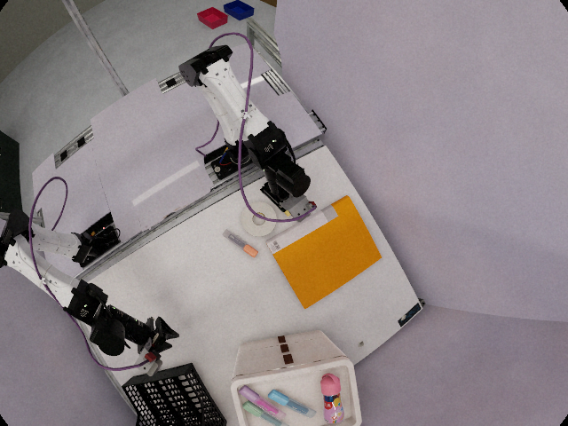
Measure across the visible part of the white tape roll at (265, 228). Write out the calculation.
True size ≈ 10.1 cm
Edge pixels: (241, 217), (270, 232)
Size in the image = √((270 - 241)² + (232 - 217)²) = 33 px
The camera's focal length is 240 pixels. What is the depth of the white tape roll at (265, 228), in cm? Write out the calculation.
Distance from the camera = focal length × true size / size in the image = 240 × 10.1 / 33 = 73.5 cm
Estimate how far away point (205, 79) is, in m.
0.420
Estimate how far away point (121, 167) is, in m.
0.724
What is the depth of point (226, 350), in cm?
64.9
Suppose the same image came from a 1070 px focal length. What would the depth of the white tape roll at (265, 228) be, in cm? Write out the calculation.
Distance from the camera = focal length × true size / size in the image = 1070 × 10.1 / 33 = 327.5 cm
